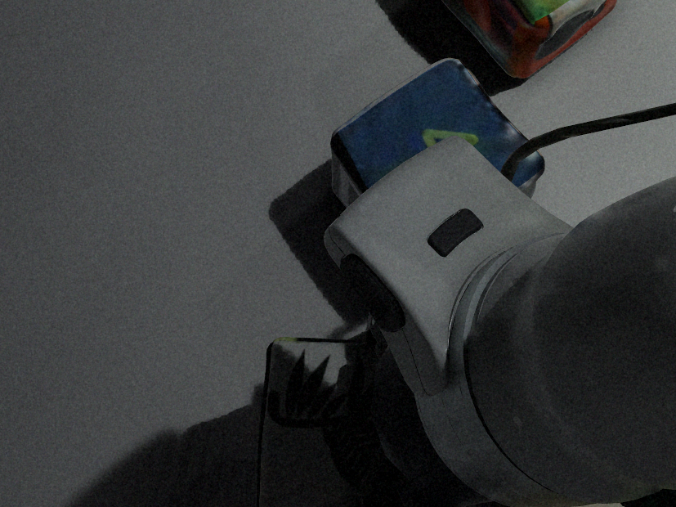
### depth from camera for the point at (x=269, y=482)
62.1 cm.

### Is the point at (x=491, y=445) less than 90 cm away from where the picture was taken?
Yep.

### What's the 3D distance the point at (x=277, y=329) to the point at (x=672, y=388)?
42.2 cm.

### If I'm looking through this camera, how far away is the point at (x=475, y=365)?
43.7 cm.

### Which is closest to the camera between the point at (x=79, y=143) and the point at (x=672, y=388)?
The point at (x=672, y=388).

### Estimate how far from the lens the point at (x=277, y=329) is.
75.6 cm.

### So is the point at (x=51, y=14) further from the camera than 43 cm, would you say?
Yep.

